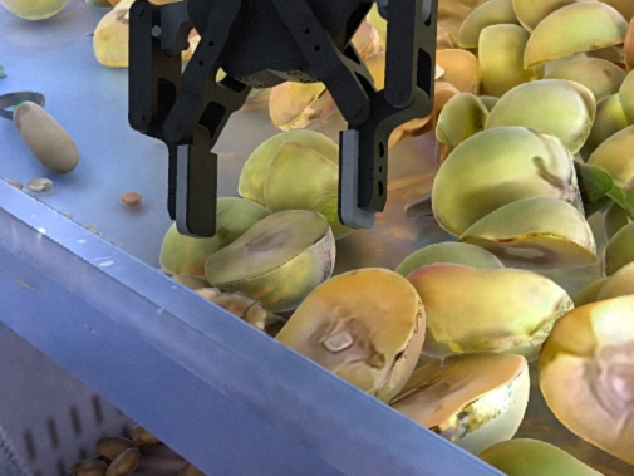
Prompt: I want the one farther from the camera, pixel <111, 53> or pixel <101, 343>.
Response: pixel <111, 53>

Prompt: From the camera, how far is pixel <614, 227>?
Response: approximately 55.6 cm

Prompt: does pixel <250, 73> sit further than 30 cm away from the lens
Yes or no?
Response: yes

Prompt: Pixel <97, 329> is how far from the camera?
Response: approximately 53.4 cm

